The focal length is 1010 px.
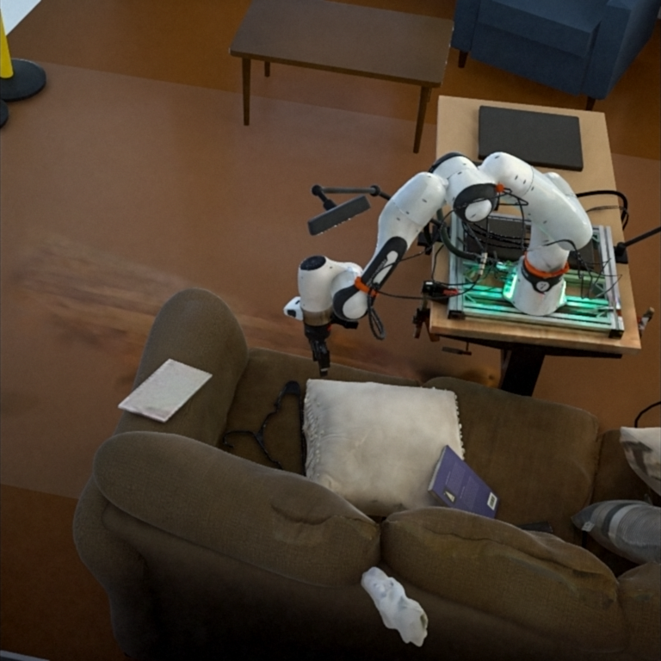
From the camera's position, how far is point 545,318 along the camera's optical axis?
2.908 m

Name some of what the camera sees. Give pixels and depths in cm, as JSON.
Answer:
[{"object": "black hanger", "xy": [291, 384], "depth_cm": 302.9}, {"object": "white rectangular slab", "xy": [164, 392], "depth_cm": 263.9}]

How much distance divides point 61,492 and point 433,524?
149.6 cm

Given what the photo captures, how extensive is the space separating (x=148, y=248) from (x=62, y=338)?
57.9 centimetres

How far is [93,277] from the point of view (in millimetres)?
3994

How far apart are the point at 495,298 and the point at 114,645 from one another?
1.511m

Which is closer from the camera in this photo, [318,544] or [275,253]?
[318,544]

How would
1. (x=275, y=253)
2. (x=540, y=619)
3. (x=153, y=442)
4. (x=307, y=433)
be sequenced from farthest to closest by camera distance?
(x=275, y=253) → (x=307, y=433) → (x=153, y=442) → (x=540, y=619)

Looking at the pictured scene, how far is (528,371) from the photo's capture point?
3034 millimetres

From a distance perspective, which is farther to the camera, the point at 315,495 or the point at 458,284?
the point at 458,284

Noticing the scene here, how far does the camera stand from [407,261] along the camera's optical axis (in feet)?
13.686

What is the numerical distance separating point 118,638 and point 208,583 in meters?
0.452

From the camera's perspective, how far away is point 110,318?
12.619 feet

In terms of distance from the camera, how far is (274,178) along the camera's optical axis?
449.1 cm

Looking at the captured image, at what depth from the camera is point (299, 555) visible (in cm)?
224.4

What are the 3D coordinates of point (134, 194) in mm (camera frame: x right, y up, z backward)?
(-846, 586, -4356)

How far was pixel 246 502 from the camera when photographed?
2.308 m

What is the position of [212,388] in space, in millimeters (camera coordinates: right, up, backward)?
(-327, -161, -2788)
